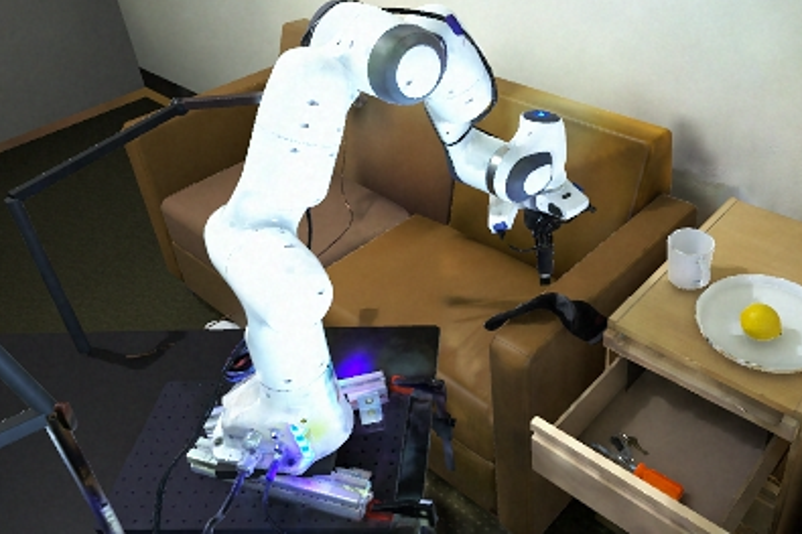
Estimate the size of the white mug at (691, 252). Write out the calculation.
Physical size ≈ 12.4 cm
Edge pixels: (691, 229), (691, 288)
Size in pixels = 288 - 229 = 59 px
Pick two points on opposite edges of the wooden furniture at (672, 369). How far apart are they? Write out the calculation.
Physical size ≈ 38.4 cm
Edge pixels: (603, 335), (797, 432)
Size in pixels = sqrt((797 - 603)^2 + (432 - 335)^2) = 217 px
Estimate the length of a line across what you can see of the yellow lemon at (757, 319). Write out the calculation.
Physical size ≈ 7.0 cm
Edge pixels: (747, 308), (775, 337)
Size in pixels = sqrt((775 - 747)^2 + (337 - 308)^2) = 40 px
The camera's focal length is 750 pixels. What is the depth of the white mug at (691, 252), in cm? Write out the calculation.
Depth = focal length * physical size / size in pixels = 750 * 12.4 / 59 = 157.6 cm
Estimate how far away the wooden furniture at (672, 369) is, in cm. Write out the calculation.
Depth = focal length * physical size / size in pixels = 750 * 38.4 / 217 = 132.7 cm
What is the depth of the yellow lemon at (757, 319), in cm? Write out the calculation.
Depth = focal length * physical size / size in pixels = 750 * 7.0 / 40 = 131.2 cm
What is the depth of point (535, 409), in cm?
155.3
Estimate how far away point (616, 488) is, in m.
1.286
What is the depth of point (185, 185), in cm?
258.6
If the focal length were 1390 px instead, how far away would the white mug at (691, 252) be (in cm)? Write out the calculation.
Depth = focal length * physical size / size in pixels = 1390 * 12.4 / 59 = 292.1 cm
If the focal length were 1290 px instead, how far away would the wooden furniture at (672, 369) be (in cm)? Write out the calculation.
Depth = focal length * physical size / size in pixels = 1290 * 38.4 / 217 = 228.3 cm
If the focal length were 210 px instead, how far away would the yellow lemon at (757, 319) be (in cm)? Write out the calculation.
Depth = focal length * physical size / size in pixels = 210 * 7.0 / 40 = 36.8 cm
